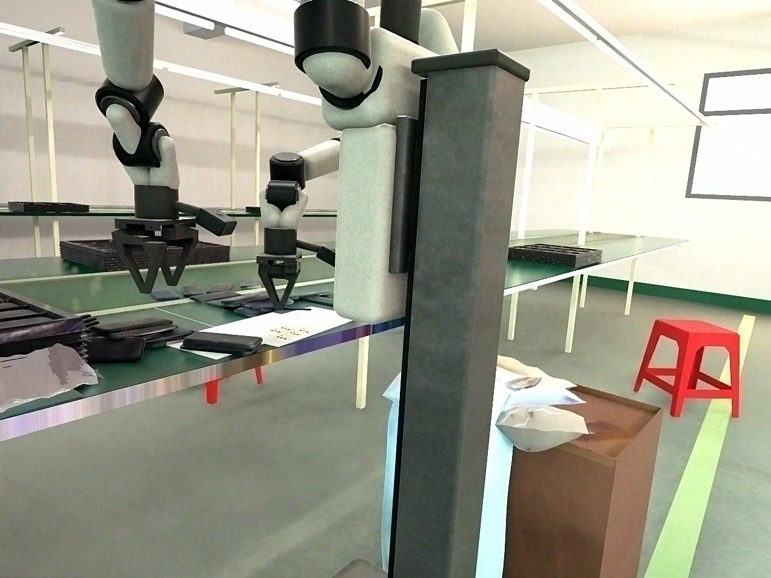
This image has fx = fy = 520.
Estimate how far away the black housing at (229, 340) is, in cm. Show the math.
Physical size ≈ 11.8 cm
Opposite edges: (188, 336), (259, 343)
Size in pixels = √((259 - 188)² + (343 - 336)²) = 71 px
Depth = focal length · physical size / size in pixels = 520 · 11.8 / 71 = 86.4 cm
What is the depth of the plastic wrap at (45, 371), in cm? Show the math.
Physical size ≈ 6.7 cm
Opposite edges: (40, 349), (54, 403)
Size in pixels = √((54 - 40)² + (403 - 349)²) = 56 px
Depth = focal length · physical size / size in pixels = 520 · 6.7 / 56 = 62.2 cm
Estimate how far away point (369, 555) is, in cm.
152.8
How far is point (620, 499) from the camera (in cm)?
117.8
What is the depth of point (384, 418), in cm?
246.3
